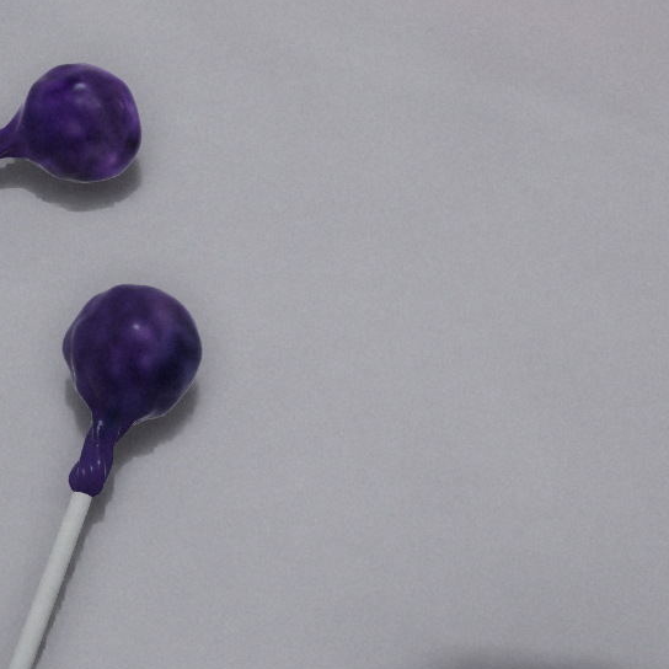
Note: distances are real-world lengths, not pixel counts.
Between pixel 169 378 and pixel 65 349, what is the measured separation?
2.1cm

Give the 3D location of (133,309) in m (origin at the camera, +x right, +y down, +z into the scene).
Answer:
(-0.038, -0.005, 0.168)

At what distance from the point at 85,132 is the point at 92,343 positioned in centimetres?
5.6

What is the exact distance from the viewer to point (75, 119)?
0.196 m

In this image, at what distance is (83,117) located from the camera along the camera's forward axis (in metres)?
0.197

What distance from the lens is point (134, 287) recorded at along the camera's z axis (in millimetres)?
175

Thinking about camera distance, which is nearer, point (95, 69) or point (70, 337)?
point (70, 337)

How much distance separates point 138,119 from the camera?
8.15 inches

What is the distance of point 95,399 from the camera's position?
169 mm

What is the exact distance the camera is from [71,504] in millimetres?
162

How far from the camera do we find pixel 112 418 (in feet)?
0.549

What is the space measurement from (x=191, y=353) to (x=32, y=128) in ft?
0.221

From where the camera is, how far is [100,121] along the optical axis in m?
0.198

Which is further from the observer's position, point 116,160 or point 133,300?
point 116,160

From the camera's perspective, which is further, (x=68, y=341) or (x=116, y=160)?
(x=116, y=160)

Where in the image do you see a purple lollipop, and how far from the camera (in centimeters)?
[75, 117], 19.6 centimeters

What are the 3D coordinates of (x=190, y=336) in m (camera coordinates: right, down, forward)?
(-0.028, 0.000, 0.174)
